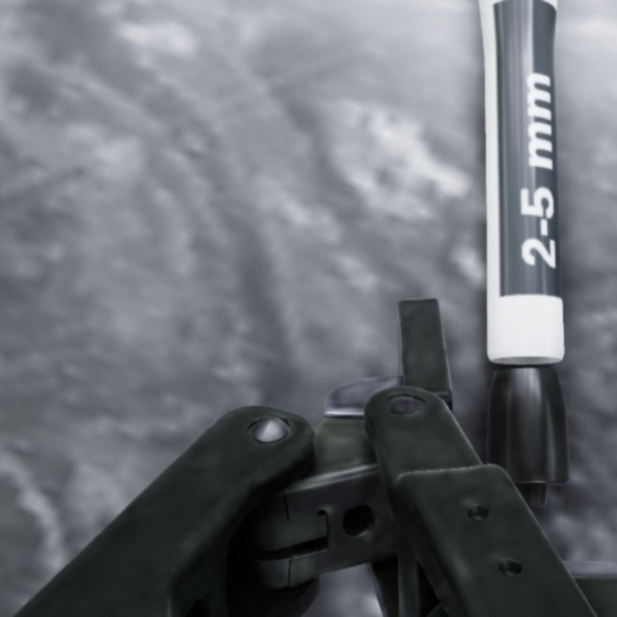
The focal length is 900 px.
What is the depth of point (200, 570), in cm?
9.5
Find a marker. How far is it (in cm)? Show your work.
Position in the image: (518, 120)
Edges: (487, 182), (558, 181)
Size in pixels = sqrt((558 - 487)**2 + (182 - 181)**2) = 71 px
Real size ~ 1.4 cm
Distance = focal length * real size / size in pixels = 900 * 1.4 / 71 = 17.7 cm
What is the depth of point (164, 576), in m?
0.090
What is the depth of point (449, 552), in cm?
8.6
